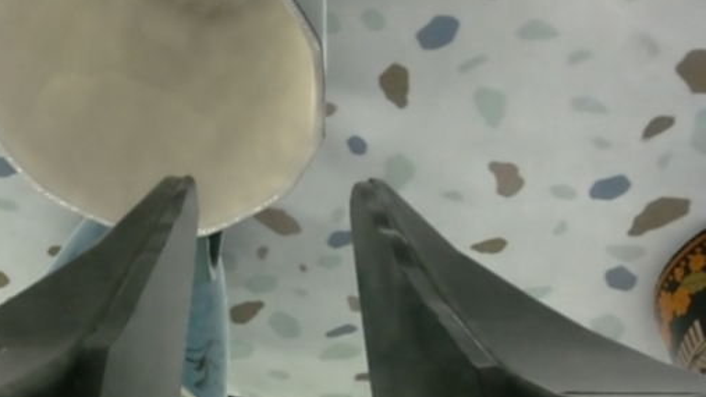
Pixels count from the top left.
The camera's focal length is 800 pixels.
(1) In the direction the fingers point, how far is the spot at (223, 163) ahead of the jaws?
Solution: Approximately 0.040 meters.
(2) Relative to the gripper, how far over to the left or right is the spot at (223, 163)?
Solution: Left: 0.013 meters.
